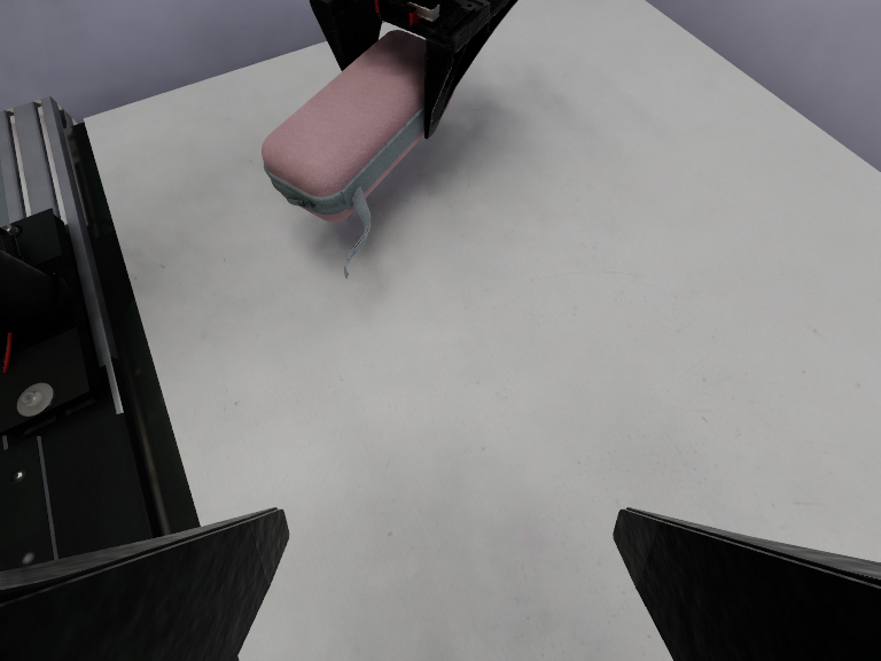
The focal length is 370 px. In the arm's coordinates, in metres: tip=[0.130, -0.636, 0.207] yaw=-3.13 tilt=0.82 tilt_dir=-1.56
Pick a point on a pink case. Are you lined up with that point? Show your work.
Pink case: pixel (384, 123)
Spot straight below the gripper: (444, 491)
Error right in the image ≈ -0.043 m
Error up in the image ≈ 0.250 m
Image right, in the arm's axes = (cos(yaw), sin(yaw)) = (cos(-3.13), sin(-3.13)) = (-1.000, -0.012)
Image up, in the arm's axes = (-sin(yaw), cos(yaw)) = (0.012, -1.000)
Move = error right * image right + error up * image up = -0.043 * (-1.000, -0.012) + 0.250 * (0.012, -1.000) = (0.046, -0.249) m
New position = tip + move = (0.130, -0.636) + (0.046, -0.249) = (0.176, -0.885) m
Length of the move = sqrt(0.046^2 + (-0.249)^2) = 0.253 m
Lined up (within 0.02 m)? 0.253 >= 0.02, so no
